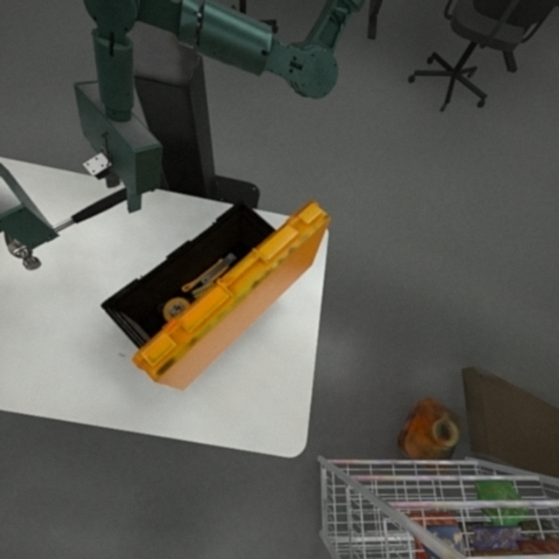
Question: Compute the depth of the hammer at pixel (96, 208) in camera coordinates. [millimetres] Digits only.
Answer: 582

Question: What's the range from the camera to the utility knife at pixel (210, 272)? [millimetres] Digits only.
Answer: 734

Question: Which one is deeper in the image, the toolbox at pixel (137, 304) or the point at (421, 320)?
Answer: point at (421, 320)

